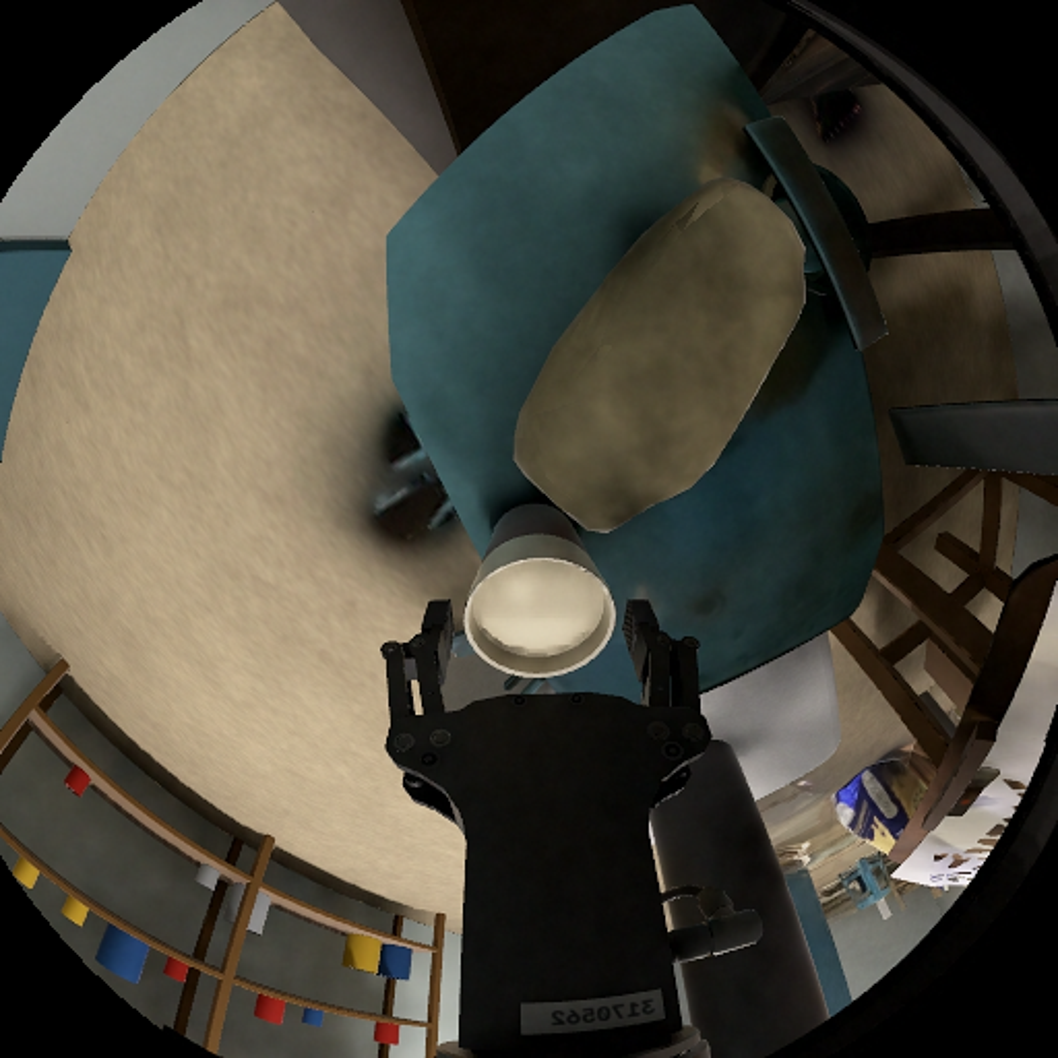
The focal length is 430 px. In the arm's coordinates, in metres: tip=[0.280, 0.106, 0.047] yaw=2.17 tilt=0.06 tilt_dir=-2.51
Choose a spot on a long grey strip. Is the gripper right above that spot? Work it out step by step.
Long grey strip: at (978, 430)
Where the gripper would land: (538, 602)
Error right in the picture ≈ 0.249 m
Error up in the picture ≈ 0.099 m
Picture right, in the arm's axes = (cos(yaw), sin(yaw)) = (cos(2.17), sin(2.17)) = (-0.564, 0.826)
Picture up, in the arm's axes = (-sin(yaw), cos(yaw)) = (-0.826, -0.564)
Move = error right × picture right + error up × picture up = 0.249 × (-0.564, 0.826) + 0.099 × (-0.826, -0.564) = (-0.222, 0.150) m
Target = tip + move = (0.280, 0.106) + (-0.222, 0.150) = (0.058, 0.256) m
Length of the move = √((-0.222)² + 0.150²) = 0.268 m
Lined up (within 0.02 m)? 0.268 ≥ 0.02, so no
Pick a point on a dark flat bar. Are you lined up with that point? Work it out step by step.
Dark flat bar: at (835, 234)
Where the gripper would land: (538, 602)
Error right in the picture ≈ 0.139 m
Error up in the picture ≈ 0.177 m
Picture right, in the arm's axes = (cos(yaw), sin(yaw)) = (cos(2.17), sin(2.17)) = (-0.564, 0.826)
Picture up, in the arm's axes = (-sin(yaw), cos(yaw)) = (-0.826, -0.564)
Move = error right × picture right + error up × picture up = 0.139 × (-0.564, 0.826) + 0.177 × (-0.826, -0.564) = (-0.225, 0.015) m
Target = tip + move = (0.280, 0.106) + (-0.225, 0.015) = (0.055, 0.121) m
Length of the move = √((-0.225)² + 0.015²) = 0.225 m
Lined up (within 0.02 m)? 0.225 ≥ 0.02, so no
